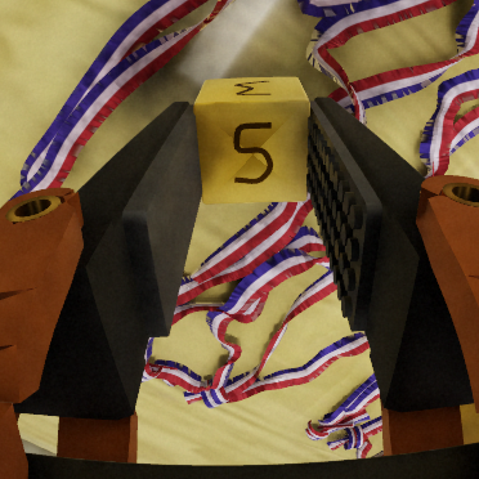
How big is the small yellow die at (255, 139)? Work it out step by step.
Actual span ≈ 2.5 cm
Edges: (198, 141), (307, 138)
Apparent span = √((307 − 198)² + (141 − 138)²) = 109 px
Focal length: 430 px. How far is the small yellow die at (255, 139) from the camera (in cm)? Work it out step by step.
Distance from the camera = focal length × actual span / apparent span = 430 × 2.5 / 109 = 9.9 cm
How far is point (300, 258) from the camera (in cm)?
14.8
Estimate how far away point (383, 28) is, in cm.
11.0
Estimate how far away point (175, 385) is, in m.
0.20
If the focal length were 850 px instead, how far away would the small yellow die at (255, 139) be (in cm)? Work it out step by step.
Distance from the camera = focal length × actual span / apparent span = 850 × 2.5 / 109 = 19.5 cm
